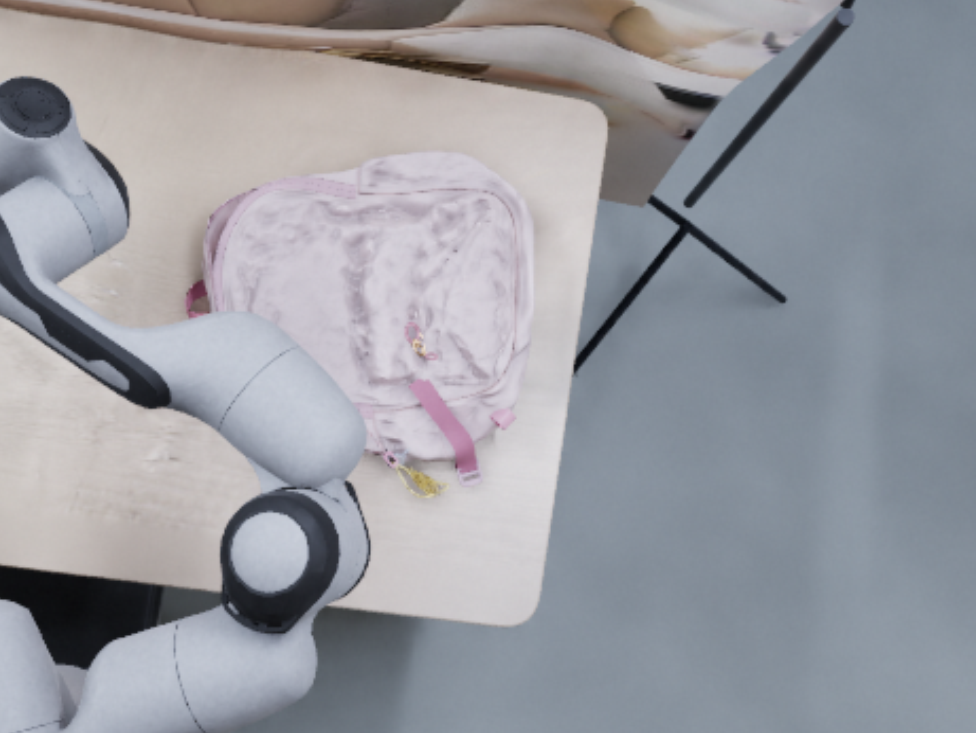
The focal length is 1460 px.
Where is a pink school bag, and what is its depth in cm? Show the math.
Pixel: (443, 234)
Endpoints: (264, 184), (522, 386)
Apparent span = √((522 − 264)² + (386 − 184)²) = 328 px
Physical span ≈ 39.9 cm
Distance from the camera = focal length × physical span / apparent span = 1460 × 39.9 / 328 = 177.6 cm
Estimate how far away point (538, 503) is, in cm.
181.5
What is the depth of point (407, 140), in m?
1.905
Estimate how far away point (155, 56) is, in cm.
189.4
